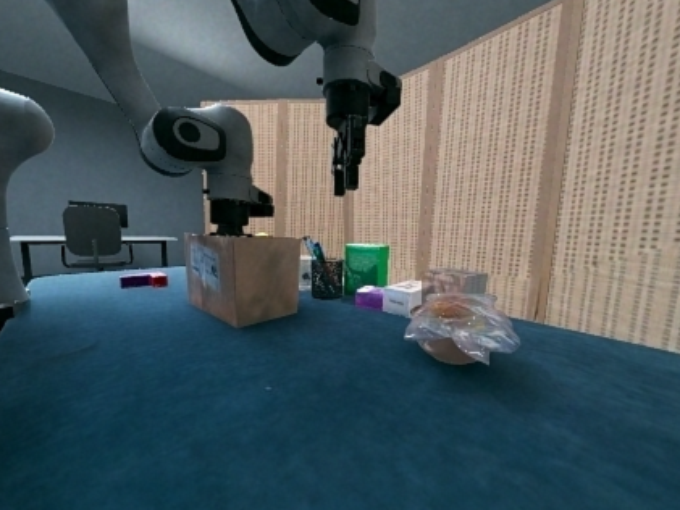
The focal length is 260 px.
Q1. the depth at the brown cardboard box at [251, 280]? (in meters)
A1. 0.435m.

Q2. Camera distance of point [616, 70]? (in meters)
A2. 0.731m.

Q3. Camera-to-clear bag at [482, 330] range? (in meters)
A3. 0.263m.

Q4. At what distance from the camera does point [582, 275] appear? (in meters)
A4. 0.794m.

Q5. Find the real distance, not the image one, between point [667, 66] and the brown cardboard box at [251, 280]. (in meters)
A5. 1.083m.

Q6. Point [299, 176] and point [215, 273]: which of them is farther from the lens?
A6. Point [299, 176].

